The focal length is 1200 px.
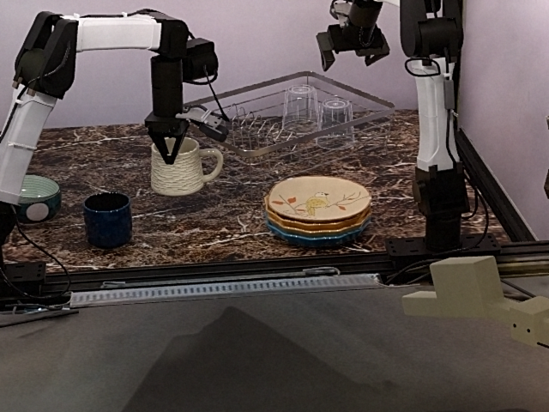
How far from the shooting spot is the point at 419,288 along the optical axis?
80.40 inches

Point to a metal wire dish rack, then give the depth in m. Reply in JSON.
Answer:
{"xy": [384, 112], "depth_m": 2.511}

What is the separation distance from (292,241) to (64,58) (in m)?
0.536

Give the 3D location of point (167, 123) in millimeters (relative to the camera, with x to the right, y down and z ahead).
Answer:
(-193, -150, 2172)

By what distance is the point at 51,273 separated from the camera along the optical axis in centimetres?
212.4

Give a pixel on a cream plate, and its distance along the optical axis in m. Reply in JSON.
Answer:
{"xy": [298, 200], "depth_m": 2.268}

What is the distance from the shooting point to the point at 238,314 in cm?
197.5

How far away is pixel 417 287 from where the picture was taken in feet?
6.710

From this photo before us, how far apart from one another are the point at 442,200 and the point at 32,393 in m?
0.777

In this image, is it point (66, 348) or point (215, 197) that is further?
point (215, 197)

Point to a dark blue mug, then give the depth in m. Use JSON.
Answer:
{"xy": [100, 226], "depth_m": 2.170}

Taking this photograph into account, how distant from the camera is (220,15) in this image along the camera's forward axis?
273.1 cm

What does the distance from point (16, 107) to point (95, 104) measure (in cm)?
79.5

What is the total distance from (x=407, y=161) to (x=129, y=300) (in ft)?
2.576

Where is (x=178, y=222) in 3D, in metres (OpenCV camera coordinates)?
(-0.183, 0.032, 2.300)

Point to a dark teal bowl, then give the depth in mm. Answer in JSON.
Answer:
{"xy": [43, 215], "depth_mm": 2265}

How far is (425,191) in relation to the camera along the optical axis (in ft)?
6.835

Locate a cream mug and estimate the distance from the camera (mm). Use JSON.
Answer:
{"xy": [185, 179], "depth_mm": 2269}

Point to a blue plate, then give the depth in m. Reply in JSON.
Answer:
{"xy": [304, 240], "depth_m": 2.175}

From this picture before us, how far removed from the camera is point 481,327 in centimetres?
192.5

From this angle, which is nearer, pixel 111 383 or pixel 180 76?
pixel 111 383

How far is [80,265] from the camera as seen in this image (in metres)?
2.149

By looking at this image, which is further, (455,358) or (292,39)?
(292,39)
